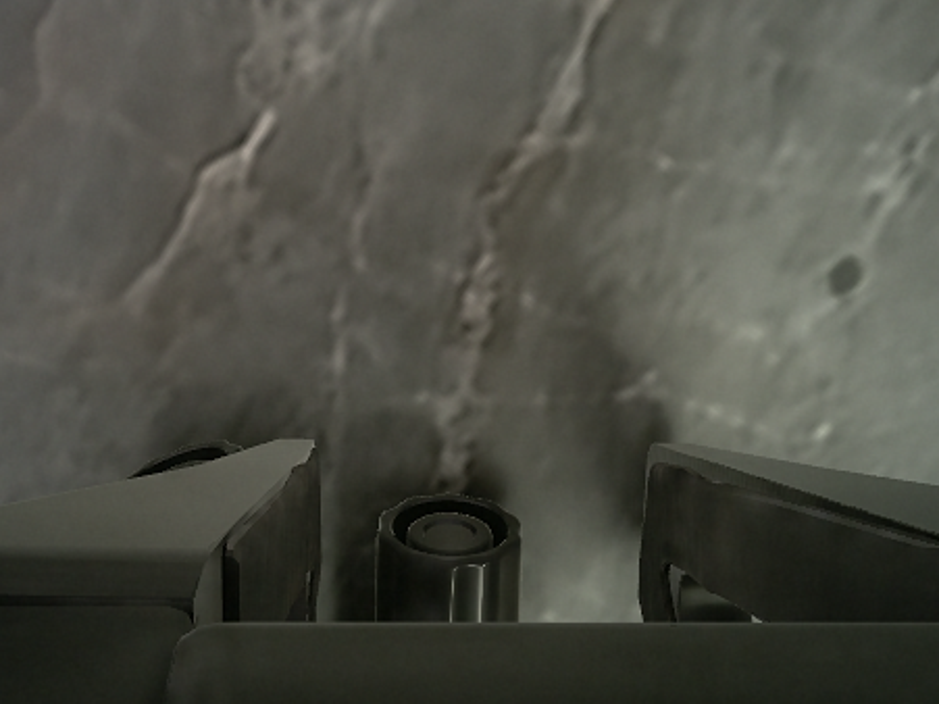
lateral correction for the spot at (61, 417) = left
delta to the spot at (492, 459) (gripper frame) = 1 millimeter to the right / 2 millimeters up / 7 millimeters forward
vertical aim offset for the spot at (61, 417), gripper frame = 4 millimeters up
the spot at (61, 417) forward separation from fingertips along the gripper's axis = 13 millimeters
